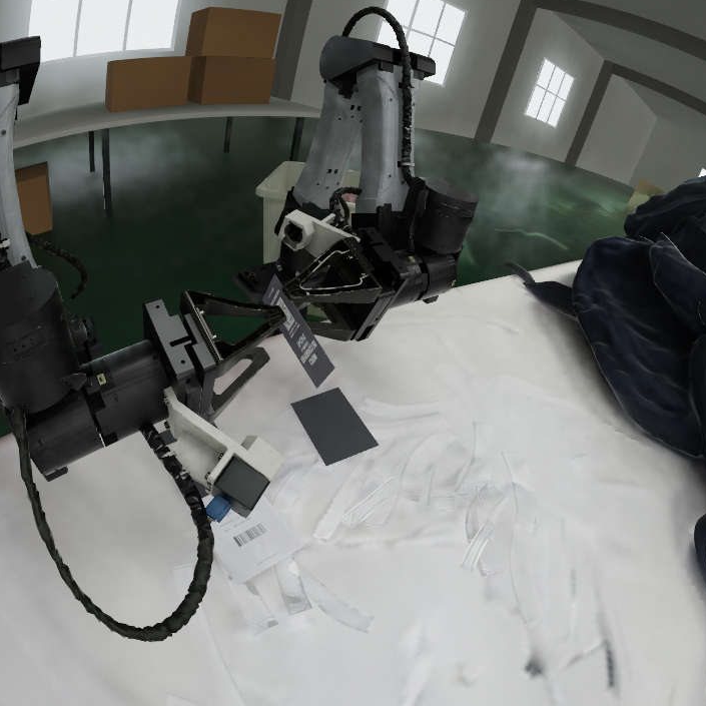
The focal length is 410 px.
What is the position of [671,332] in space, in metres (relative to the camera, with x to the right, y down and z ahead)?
(0.603, -0.054, 0.615)

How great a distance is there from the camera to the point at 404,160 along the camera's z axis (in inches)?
16.52

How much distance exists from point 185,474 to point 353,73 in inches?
18.61

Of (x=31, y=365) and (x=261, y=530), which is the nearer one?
(x=31, y=365)

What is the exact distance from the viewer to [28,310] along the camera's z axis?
0.157 m

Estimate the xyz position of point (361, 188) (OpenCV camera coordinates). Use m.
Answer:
(0.006, -0.194, 0.458)

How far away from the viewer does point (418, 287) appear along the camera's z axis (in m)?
0.399

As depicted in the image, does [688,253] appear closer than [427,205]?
No

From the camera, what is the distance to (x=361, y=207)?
45.9 cm

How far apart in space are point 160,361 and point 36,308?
0.323 feet

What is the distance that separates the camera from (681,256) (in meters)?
0.558

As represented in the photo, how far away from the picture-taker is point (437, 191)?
1.185 feet

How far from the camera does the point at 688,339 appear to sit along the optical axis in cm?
60.2

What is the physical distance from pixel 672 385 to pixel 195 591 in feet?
2.305

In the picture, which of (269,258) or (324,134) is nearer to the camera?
(324,134)

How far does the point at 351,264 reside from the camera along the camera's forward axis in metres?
0.353

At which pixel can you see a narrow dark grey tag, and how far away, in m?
(306, 348), 0.325 m

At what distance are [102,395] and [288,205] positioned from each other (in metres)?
0.478
